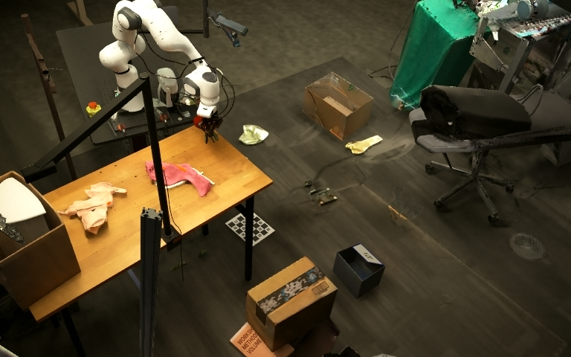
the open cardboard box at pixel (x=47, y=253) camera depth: 1.99 meters
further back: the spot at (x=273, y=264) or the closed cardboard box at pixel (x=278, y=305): the spot at (x=273, y=264)
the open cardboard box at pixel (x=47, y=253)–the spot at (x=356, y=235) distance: 2.10 meters
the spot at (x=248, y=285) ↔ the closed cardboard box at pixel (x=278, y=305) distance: 1.03 meters
